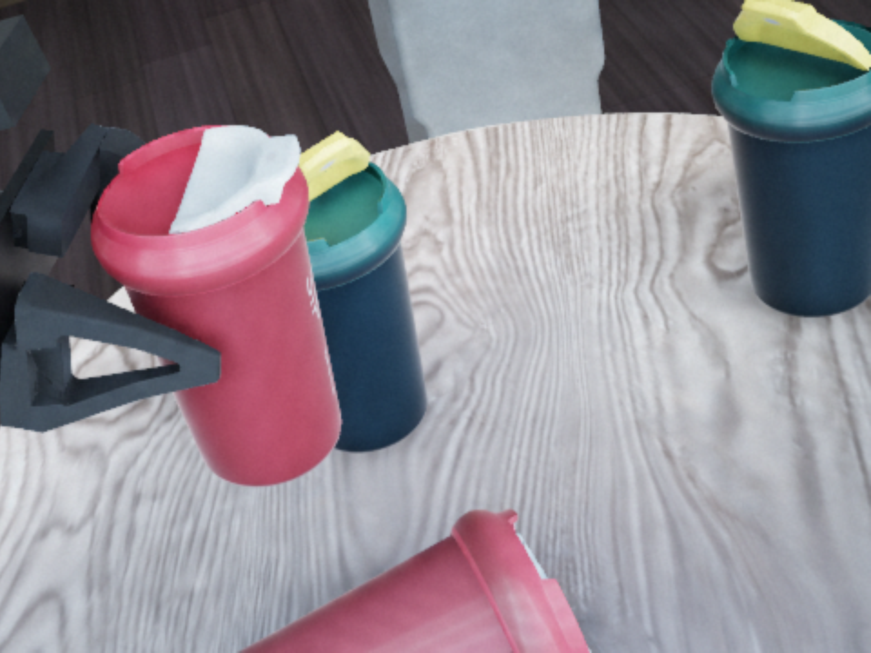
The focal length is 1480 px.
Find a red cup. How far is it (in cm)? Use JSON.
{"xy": [204, 225], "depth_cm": 54.1}
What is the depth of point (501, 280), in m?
0.85
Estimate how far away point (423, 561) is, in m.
0.59
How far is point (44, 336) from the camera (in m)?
0.55
